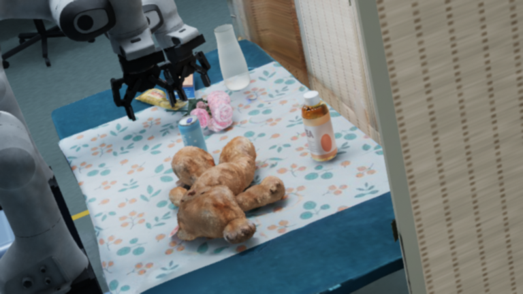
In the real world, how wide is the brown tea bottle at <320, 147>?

About 7 cm

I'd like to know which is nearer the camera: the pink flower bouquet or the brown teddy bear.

The brown teddy bear

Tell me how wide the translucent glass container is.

About 7 cm

